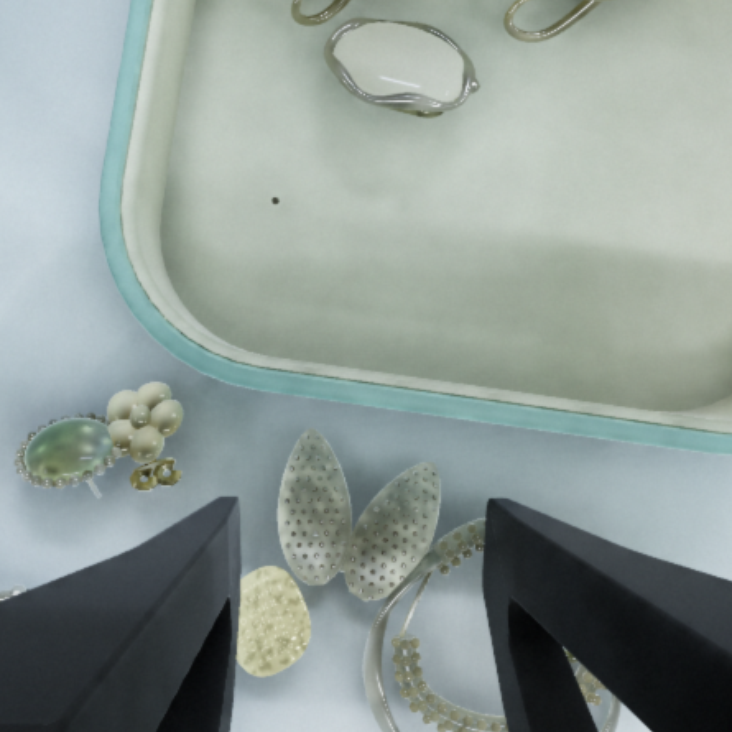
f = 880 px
Input: How much is the distance from the white silver rimmed earring at pixel column 374, row 63 to the butterfly earring at pixel column 389, row 523 (centimetres)? A rough figure will do.
Output: 7 cm
Input: Camera-to-green stone earring at pixel column 55, row 456 range (centimetres)? A rough figure will do.
Output: 13 cm
Input: Measure the straight-line distance from the curved beaded jewelry at pixel column 454, row 714 to the green stone earring at pixel column 55, row 456. Measure in centimetres. A rough figure will do.
Output: 7 cm
Input: Need depth of pixel column 318, row 477 from the camera. Measure in centimetres. A rough figure will do.
Output: 14 cm
Input: What is the true 3D distance from pixel column 408, row 694 to pixel column 318, row 477 (centimetres)? A rough figure will do.
Output: 4 cm
Input: Is distance camera to the butterfly earring at pixel column 389, row 523 smaller than 8 cm?
Output: No
Input: How far is the curved beaded jewelry at pixel column 454, row 714 from me, looking through this camera (centimetres)? A rough figure will do.
Output: 14 cm
